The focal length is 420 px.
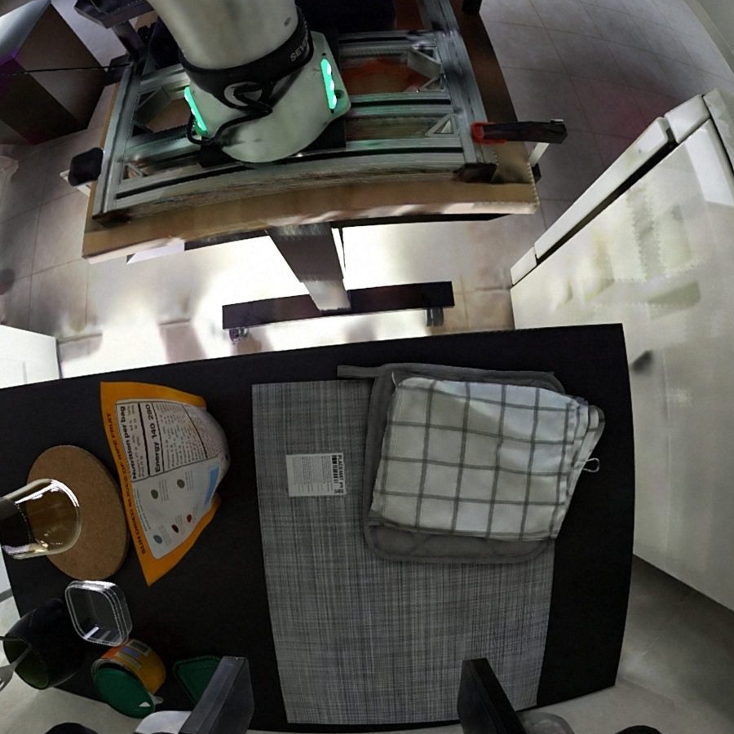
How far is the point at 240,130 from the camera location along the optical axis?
0.370 meters

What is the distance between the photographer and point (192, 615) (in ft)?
1.351

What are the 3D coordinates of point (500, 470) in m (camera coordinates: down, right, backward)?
(0.106, 0.138, -0.407)

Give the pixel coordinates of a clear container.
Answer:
(99, 613)

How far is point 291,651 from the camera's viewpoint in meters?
0.405

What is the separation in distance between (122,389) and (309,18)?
520mm

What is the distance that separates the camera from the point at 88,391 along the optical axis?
437 millimetres

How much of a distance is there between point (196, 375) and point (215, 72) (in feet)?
1.024

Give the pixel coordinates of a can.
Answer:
(156, 674)

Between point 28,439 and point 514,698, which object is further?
point 28,439

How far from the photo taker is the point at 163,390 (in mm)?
325

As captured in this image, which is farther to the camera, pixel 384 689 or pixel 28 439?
pixel 28 439

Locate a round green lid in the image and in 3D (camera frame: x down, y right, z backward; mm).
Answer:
[130,695], at (399, -291, -338)

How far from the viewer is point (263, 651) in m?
0.407

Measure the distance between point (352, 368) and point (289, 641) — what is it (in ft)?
1.073

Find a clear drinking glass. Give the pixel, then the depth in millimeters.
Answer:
[58,514], 354 millimeters

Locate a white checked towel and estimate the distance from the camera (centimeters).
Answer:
(474,467), 40.8 centimeters

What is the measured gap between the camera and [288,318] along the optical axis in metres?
1.080

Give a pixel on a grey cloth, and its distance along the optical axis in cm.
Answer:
(457,546), 40.4 cm

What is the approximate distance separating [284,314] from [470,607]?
85.8 cm

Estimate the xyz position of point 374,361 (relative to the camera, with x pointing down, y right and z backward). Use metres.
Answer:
(-0.006, 0.008, -0.435)

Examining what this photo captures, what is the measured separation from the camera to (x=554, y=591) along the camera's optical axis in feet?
1.342

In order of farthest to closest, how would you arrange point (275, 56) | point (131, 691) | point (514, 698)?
1. point (514, 698)
2. point (131, 691)
3. point (275, 56)
